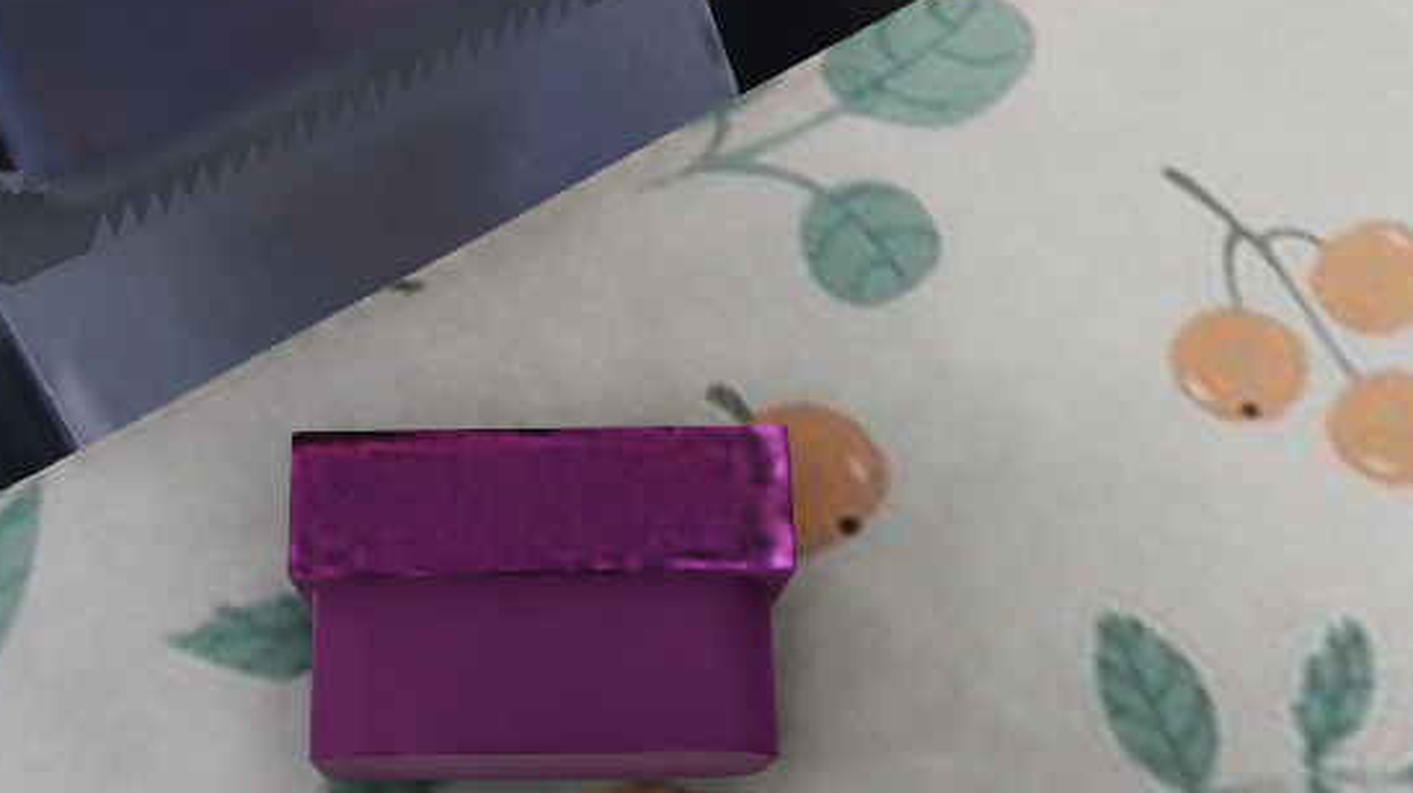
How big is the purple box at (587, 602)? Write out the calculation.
True size ≈ 5.9 cm
Edges: (307, 607), (774, 600)
Apparent size = √((774 − 307)² + (607 − 600)²) = 467 px
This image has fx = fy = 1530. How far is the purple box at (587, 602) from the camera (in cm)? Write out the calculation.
Distance = focal length × true size ÷ apparent size = 1530 × 5.9 ÷ 467 = 19.3 cm
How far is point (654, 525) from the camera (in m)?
0.191
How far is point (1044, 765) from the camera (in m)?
0.209
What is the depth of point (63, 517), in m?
0.227
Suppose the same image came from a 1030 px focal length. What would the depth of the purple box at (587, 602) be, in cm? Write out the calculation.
Distance = focal length × true size ÷ apparent size = 1030 × 5.9 ÷ 467 = 13.0 cm
